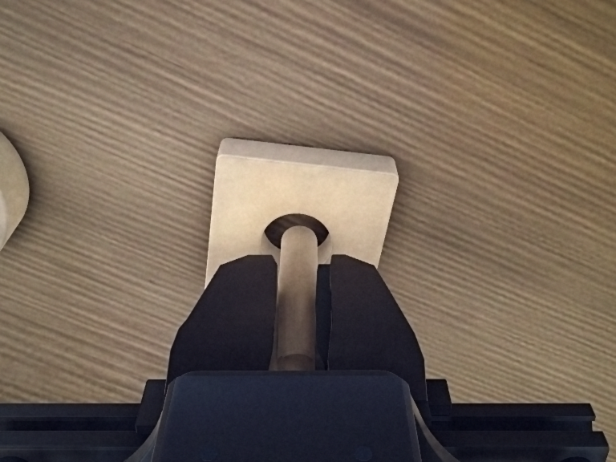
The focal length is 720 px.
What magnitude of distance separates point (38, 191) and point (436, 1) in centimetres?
10.8

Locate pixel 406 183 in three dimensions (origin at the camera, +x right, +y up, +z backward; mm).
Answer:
(25, 12, -183)

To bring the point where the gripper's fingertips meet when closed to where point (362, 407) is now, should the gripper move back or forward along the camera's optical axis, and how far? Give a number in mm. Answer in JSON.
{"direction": "back", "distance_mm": 78}

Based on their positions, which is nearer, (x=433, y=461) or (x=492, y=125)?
(x=433, y=461)

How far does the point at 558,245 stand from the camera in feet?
0.634

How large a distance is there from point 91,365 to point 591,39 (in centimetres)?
16.2

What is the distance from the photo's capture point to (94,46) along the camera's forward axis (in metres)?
0.165

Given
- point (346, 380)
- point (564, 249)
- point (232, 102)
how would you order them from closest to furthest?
point (346, 380)
point (232, 102)
point (564, 249)

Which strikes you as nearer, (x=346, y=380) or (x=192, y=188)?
(x=346, y=380)

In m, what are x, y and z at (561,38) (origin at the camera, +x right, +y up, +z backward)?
(0.058, 0.044, -0.164)

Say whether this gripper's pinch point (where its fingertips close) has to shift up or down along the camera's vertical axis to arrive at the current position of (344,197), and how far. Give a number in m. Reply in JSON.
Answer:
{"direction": "up", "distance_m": 0.022}

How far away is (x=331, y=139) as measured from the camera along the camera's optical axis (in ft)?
0.581

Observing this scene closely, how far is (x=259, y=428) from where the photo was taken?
78 mm

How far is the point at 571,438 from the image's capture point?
116 millimetres

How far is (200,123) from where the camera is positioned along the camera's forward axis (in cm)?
17.5

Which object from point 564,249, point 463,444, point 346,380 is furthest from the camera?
point 564,249

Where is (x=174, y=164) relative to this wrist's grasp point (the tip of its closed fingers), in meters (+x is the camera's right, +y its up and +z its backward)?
(-0.031, 0.031, -0.022)

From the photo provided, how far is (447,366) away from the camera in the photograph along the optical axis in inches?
8.47

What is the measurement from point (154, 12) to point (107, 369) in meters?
0.109

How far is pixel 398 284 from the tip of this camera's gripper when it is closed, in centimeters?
4.9

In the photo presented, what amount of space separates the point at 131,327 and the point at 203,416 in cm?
13.4

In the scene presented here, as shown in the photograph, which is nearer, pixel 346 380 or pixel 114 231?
pixel 346 380

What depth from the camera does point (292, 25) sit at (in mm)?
163

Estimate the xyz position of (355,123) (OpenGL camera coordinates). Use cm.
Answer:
(1.2, 2.6, -17.5)

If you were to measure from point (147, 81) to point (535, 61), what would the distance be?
0.091m

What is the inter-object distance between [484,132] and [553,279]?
1.97 inches

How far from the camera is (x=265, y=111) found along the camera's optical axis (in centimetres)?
17.3
